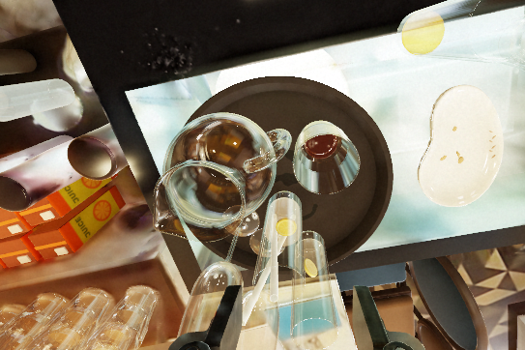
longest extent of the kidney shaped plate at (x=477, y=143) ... 19cm
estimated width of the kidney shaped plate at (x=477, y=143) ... 11cm
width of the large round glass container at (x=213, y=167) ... 13cm
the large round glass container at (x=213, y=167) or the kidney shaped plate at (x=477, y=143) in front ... the large round glass container
